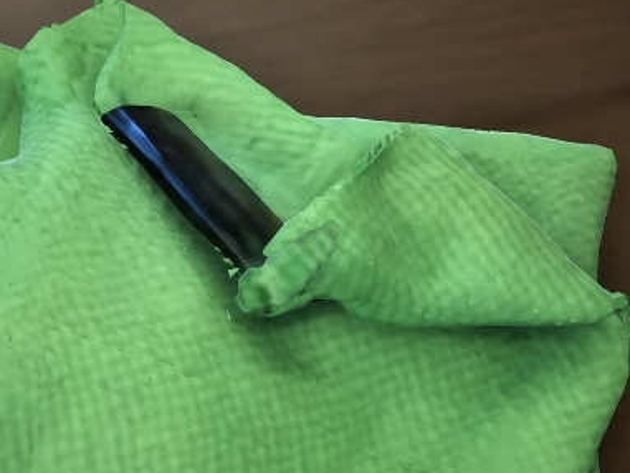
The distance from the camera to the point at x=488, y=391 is 12.2 in.
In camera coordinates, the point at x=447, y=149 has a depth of 12.3 in.
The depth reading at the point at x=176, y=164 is 12.2 in.
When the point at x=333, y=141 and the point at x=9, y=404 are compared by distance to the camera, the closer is the point at x=9, y=404.
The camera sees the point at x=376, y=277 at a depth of 11.6 in.
